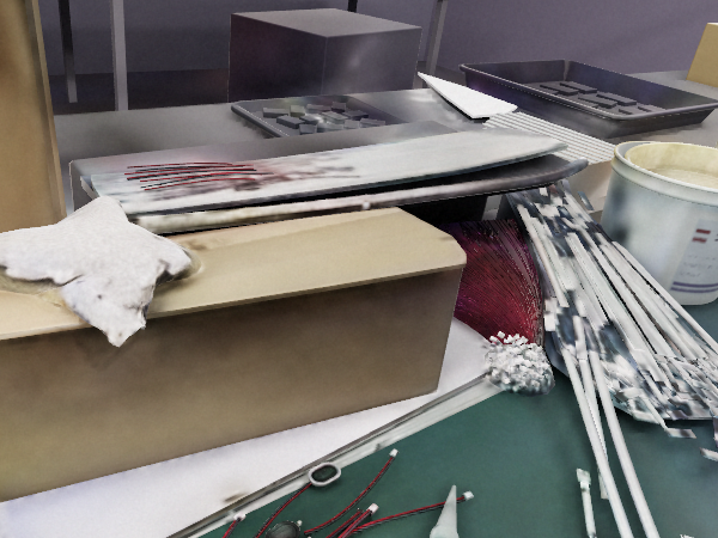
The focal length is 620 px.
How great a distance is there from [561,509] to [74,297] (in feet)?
0.849

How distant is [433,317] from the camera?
1.165 ft

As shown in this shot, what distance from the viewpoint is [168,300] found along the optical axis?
0.865ft

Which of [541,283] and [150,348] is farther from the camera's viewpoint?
[541,283]

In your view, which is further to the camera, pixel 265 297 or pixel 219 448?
pixel 219 448

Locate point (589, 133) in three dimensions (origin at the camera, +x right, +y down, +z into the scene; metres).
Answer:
(0.356, -0.212, 0.987)

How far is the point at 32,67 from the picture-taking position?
1.051 ft

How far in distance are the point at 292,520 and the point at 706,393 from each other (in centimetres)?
28.4

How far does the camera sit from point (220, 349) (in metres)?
0.295

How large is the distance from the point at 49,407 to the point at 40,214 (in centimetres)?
14.2

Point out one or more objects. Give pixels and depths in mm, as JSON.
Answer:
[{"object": "cardboard box", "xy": [280, 336], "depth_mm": 309}, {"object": "white bucket", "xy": [700, 244], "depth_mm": 504}, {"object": "white cloth", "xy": [81, 276], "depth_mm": 249}, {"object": "dark tray", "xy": [603, 103], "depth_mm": 1140}, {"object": "white sheet", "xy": [115, 506], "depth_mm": 286}]

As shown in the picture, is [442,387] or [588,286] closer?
[442,387]

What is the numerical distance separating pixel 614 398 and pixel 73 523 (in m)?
0.314

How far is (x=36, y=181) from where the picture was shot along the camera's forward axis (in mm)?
349

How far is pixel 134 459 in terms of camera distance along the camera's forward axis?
11.91 inches

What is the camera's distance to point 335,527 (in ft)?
0.982

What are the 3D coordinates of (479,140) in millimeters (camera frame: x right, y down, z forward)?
(98, -106, 514)

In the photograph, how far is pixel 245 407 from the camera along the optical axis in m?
0.320
